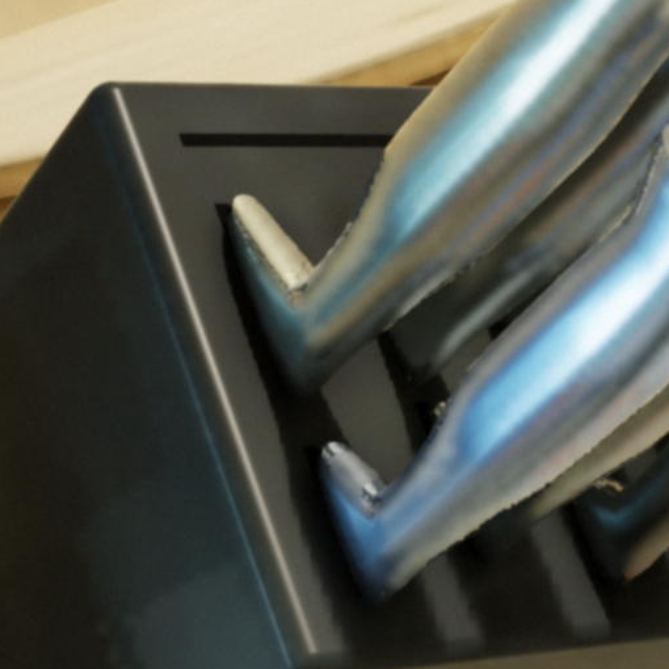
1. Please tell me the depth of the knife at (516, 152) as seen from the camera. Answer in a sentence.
From the viewpoint of this photo, the knife at (516, 152) is 51.4 cm away.
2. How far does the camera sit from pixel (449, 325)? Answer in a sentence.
From where the picture was taken, pixel (449, 325) is about 58.2 cm away.
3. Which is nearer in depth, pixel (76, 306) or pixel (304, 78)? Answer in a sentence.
In the comparison between pixel (76, 306) and pixel (304, 78), the closer to the camera is pixel (76, 306).
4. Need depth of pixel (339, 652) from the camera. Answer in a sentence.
From the lens, pixel (339, 652) is about 55.5 cm away.
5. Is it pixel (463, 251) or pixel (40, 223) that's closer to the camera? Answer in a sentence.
Of the two, pixel (463, 251) and pixel (40, 223), the one nearest the camera is pixel (463, 251).
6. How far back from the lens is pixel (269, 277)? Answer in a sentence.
The range from the camera to pixel (269, 277) is 57.7 cm.
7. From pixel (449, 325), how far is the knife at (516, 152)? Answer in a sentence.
The distance separating pixel (449, 325) and the knife at (516, 152) is roughly 7.4 cm.
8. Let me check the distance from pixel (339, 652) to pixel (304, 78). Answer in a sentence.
The 3D distance between pixel (339, 652) and pixel (304, 78) comes to 28.1 cm.
